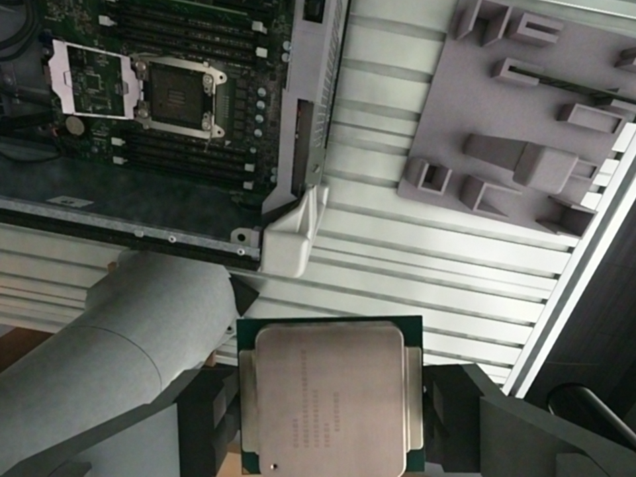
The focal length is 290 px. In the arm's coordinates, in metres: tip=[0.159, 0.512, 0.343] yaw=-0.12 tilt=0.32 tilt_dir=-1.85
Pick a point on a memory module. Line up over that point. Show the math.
Memory module: at (554, 82)
Spot straight below the gripper: (349, 180)
Offset right in the picture ≈ 0.204 m
Offset up in the picture ≈ 0.100 m
Picture right, in the arm's axes = (cos(yaw), sin(yaw)) = (cos(-0.12), sin(-0.12)) = (0.993, -0.120)
Picture up, in the arm's axes = (-sin(yaw), cos(yaw)) = (0.120, 0.993)
Move = offset right × picture right + offset up × picture up = 0.204 × (0.993, -0.120) + 0.100 × (0.120, 0.993) = (0.215, 0.075) m
Goal = tip + move = (0.159, 0.512) + (0.215, 0.075) = (0.374, 0.587) m
Distance to move = √(0.215² + 0.075²) = 0.228 m
Lined up before moving (within 0.02 m)? 0.228 ≥ 0.02, so no
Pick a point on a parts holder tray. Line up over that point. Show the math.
Parts holder tray: at (483, 122)
Spot straight below the gripper: (349, 180)
Offset right in the picture ≈ 0.149 m
Offset up in the picture ≈ 0.064 m
Picture right, in the arm's axes = (cos(yaw), sin(yaw)) = (cos(-0.12), sin(-0.12)) = (0.993, -0.120)
Picture up, in the arm's axes = (-sin(yaw), cos(yaw)) = (0.120, 0.993)
Move = offset right × picture right + offset up × picture up = 0.149 × (0.993, -0.120) + 0.064 × (0.120, 0.993) = (0.156, 0.046) m
Goal = tip + move = (0.159, 0.512) + (0.156, 0.046) = (0.315, 0.558) m
Distance to move = √(0.156² + 0.046²) = 0.163 m
Lined up before moving (within 0.02 m)? 0.163 ≥ 0.02, so no
